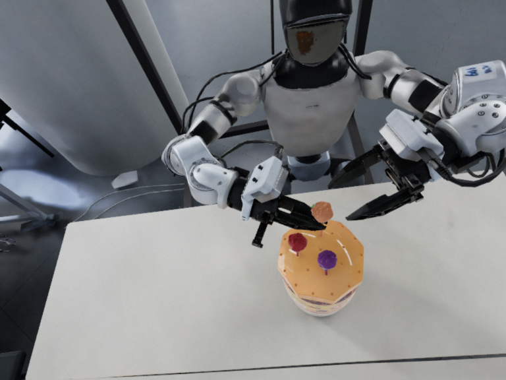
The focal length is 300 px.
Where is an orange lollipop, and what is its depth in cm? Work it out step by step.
Location: (319, 210)
Opposite edges: (315, 218), (330, 203)
Span in pixels = √((330 - 315)² + (218 - 203)²) = 21 px
Physical span ≈ 2.8 cm
Distance = focal length × physical span / span in pixels = 300 × 2.8 / 21 = 40.0 cm
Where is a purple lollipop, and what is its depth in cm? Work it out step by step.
Location: (328, 258)
Opposite edges: (319, 266), (335, 254)
Span in pixels = √((335 - 319)² + (266 - 254)²) = 20 px
Physical span ≈ 2.8 cm
Distance = focal length × physical span / span in pixels = 300 × 2.8 / 20 = 42.0 cm
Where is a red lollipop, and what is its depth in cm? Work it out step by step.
Location: (299, 241)
Opposite edges: (289, 235), (303, 249)
Span in pixels = √((303 - 289)² + (249 - 235)²) = 20 px
Physical span ≈ 2.8 cm
Distance = focal length × physical span / span in pixels = 300 × 2.8 / 20 = 42.0 cm
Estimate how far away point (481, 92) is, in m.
0.331
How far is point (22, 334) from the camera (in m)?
1.560
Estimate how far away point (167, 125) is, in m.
2.004
